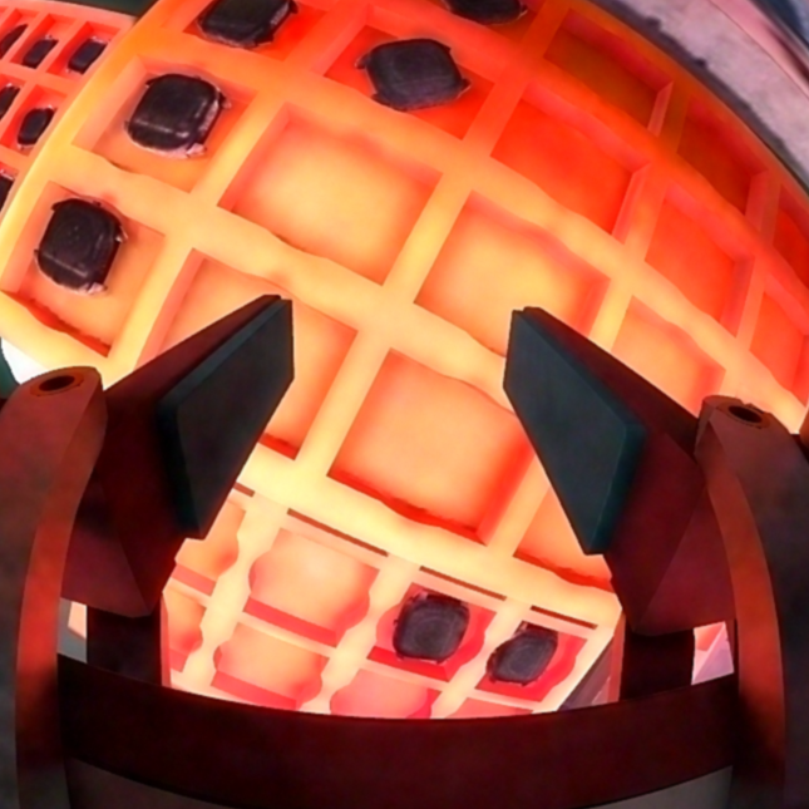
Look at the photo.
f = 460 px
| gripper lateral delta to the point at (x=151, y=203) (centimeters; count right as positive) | -11.0 |
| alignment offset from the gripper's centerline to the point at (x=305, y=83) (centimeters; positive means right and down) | -4.4, -9.3 |
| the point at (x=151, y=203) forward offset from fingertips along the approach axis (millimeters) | 85 |
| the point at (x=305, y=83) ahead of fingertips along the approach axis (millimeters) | 114 |
